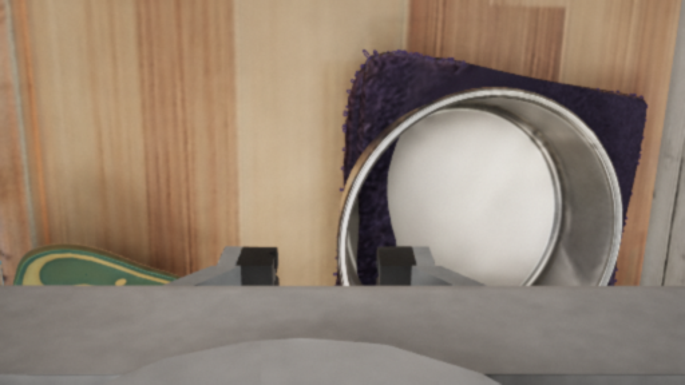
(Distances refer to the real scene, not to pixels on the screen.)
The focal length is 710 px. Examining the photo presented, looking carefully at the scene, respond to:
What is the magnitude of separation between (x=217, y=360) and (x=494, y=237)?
20.1 cm

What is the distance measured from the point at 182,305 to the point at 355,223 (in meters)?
0.113

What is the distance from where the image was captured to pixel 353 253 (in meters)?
0.249

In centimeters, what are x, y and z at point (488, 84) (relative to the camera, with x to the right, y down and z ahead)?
(5.1, -3.7, 24.7)

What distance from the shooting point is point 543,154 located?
25.7 cm

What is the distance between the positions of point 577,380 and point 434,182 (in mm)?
138

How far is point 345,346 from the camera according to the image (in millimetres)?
72

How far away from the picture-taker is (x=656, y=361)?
120mm

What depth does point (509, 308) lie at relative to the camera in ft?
0.454

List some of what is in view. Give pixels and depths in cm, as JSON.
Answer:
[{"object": "silver metal vessel", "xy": [501, 175], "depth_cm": 25.5}]

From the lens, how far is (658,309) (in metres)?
0.138

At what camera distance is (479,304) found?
0.459 ft

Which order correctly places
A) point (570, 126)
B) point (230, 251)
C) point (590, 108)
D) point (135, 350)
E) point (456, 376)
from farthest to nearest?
1. point (590, 108)
2. point (570, 126)
3. point (230, 251)
4. point (135, 350)
5. point (456, 376)

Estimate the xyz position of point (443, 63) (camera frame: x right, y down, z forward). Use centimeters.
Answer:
(3.4, -4.3, 23.8)

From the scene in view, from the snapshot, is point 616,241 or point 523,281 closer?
point 616,241

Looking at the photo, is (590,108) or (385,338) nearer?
(385,338)

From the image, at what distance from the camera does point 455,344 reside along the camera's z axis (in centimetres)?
12.5

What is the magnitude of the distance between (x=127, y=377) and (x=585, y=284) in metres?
0.204
